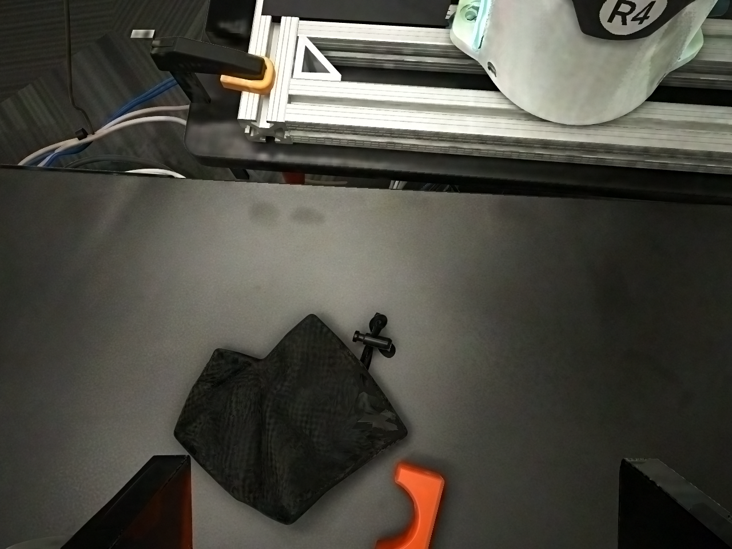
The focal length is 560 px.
> the depth at the black cloth bag at <289, 424>? Roughly is fine. Tell me briefly.
Estimated at 0.36 m.
> Please tell me the depth of the point at <81, 480> as seen from the camera. Roughly is fine. Answer in a sentence.
Its depth is about 0.38 m.
> Would you say the orange-red block at <425, 485> sits under 0.2 m away from the camera? (Y/N)
N
> How much distance lies between the point at <15, 457> and the black cloth bag at <289, 424>, point to point? Roughly is fine. Tell me briefly.
Straight line: 0.19 m.
> Between the point at <377, 187> and the point at <86, 359>, which is nearer the lens? Answer in a sentence.
The closer one is the point at <86, 359>.
> How far away from the viewer does the point at <170, 425> sit? Roughly is fine. Tell me briefly.
Somewhere near 0.39 m.
> Does the point at <15, 457> fall at a range of less than 0.2 m from the camera? (Y/N)
N
